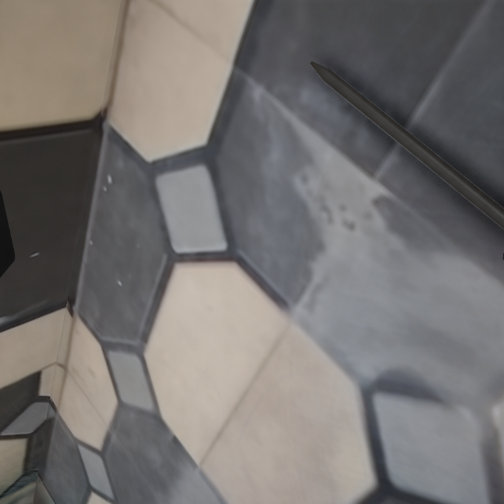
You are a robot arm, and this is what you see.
required vertical TCP shift to point [4, 369], wrist frame ... down by 8.4 in
point [33, 273] approach depth from fingertips ... 8.4 in
wrist frame vert delta from the gripper's centerline to point [171, 481] ... down by 10.2 in
jaw tip to the black screwdriver distance ... 3.4 in
Gripper-view vertical move to point [33, 273] ... down
sideways offset of point [33, 273] from fingertips ... left by 5.3 in
lateral correction for point [171, 481] ... left by 2.0 in
forward distance from fingertips along the gripper's pointing direction to point [171, 481] ... 6.5 in
